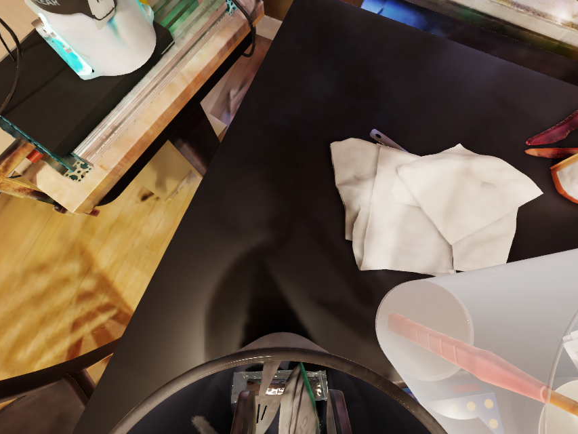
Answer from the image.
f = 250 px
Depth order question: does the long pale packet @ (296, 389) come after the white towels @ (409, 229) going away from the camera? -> No.
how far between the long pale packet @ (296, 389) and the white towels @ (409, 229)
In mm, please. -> About 316 mm.
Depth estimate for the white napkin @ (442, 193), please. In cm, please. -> About 44.0 cm.
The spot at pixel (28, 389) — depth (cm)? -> About 59.6 cm.
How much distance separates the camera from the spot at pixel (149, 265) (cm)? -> About 117.6 cm.
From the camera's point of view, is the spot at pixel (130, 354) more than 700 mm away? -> No.
